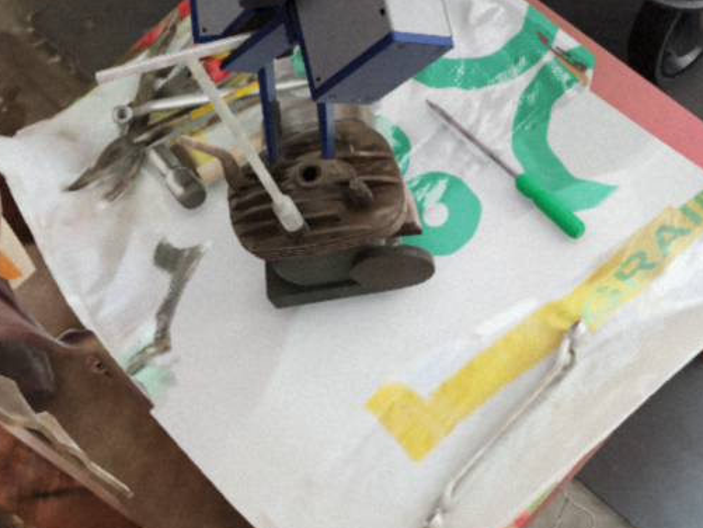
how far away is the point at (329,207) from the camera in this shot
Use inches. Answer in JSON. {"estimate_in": 40.9}
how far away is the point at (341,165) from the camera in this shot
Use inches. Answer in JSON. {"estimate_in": 41.4}
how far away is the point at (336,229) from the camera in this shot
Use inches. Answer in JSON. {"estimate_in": 40.8}
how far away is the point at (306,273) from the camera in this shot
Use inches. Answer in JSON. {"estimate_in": 44.2}
